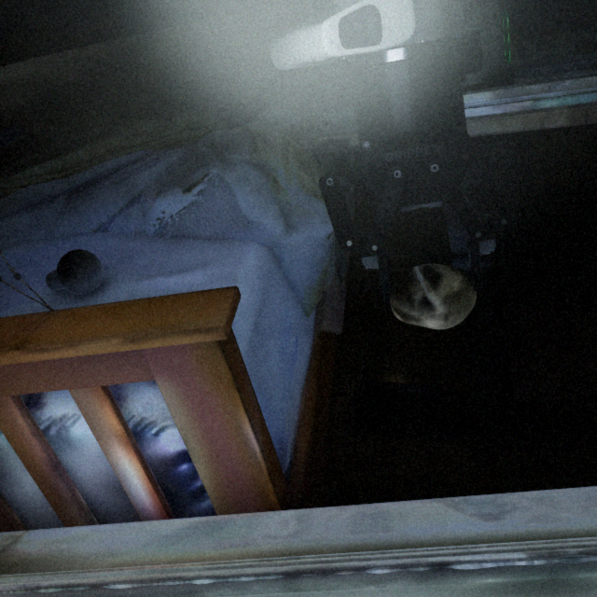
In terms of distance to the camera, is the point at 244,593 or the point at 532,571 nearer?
the point at 532,571

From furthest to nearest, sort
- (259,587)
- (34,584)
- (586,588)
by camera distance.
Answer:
(34,584), (259,587), (586,588)

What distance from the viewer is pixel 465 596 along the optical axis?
0.50 meters

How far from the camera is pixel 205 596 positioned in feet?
1.74

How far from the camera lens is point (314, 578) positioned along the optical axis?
51.5 centimetres

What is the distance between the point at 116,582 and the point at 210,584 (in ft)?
0.28

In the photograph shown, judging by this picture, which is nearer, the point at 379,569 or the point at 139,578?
the point at 379,569

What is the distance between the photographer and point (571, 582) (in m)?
0.48

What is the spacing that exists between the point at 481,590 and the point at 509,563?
0.104 ft

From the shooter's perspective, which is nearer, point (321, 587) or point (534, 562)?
point (534, 562)

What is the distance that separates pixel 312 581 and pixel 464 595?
118 mm

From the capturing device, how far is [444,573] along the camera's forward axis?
494 millimetres

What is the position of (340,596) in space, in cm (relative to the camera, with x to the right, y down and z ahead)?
(3.3, 23.6, 51.3)

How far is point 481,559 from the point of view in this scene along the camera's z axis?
0.49 meters

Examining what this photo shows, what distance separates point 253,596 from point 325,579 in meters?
0.06

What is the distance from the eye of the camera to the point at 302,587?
20.28 inches

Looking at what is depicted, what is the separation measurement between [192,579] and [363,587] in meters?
0.14

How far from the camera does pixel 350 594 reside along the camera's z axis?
20.10 inches

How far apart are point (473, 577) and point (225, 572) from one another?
0.654ft

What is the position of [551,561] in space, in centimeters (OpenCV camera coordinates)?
(18.7, 19.4, 47.8)

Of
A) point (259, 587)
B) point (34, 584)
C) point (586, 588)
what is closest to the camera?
point (586, 588)

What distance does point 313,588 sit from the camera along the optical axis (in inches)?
20.20

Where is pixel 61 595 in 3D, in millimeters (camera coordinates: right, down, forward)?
(-205, 256, 559)
